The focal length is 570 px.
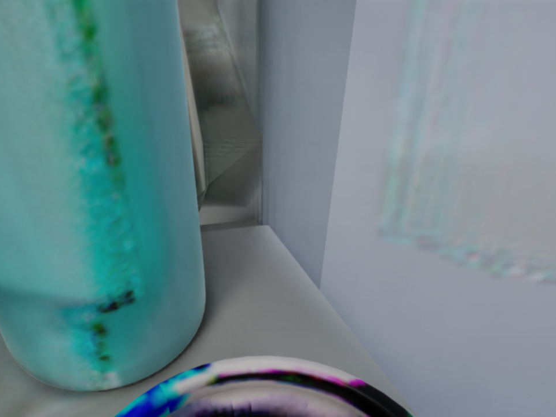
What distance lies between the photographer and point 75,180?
0.408ft

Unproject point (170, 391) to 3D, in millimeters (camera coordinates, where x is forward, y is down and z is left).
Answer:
(95, 31, 18)

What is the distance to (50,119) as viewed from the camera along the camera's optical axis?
0.371 feet

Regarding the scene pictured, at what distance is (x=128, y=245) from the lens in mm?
143

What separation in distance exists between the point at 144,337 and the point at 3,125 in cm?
7.9

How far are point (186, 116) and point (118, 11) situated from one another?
0.043 meters

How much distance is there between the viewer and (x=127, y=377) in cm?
17.5

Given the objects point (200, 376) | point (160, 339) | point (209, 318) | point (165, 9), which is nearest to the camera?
point (200, 376)

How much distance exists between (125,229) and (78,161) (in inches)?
0.96

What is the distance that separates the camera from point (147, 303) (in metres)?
0.160

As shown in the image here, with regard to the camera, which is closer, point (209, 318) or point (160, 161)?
point (160, 161)

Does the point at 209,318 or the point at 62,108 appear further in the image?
the point at 209,318

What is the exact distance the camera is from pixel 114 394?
17.7cm

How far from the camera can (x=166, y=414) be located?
3.81 inches

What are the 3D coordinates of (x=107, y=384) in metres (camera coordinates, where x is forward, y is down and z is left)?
(0.173, 0.054, 0.053)

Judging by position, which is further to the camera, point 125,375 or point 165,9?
point 125,375

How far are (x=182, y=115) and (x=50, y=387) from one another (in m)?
0.099

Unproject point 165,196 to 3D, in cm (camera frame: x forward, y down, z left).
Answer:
(14.5, -0.3, 2.9)

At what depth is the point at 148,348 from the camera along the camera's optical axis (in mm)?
171

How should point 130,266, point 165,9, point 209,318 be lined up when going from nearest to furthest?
1. point 165,9
2. point 130,266
3. point 209,318

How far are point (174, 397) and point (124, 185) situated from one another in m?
0.055

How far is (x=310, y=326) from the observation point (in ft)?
0.654

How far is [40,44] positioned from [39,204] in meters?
0.038
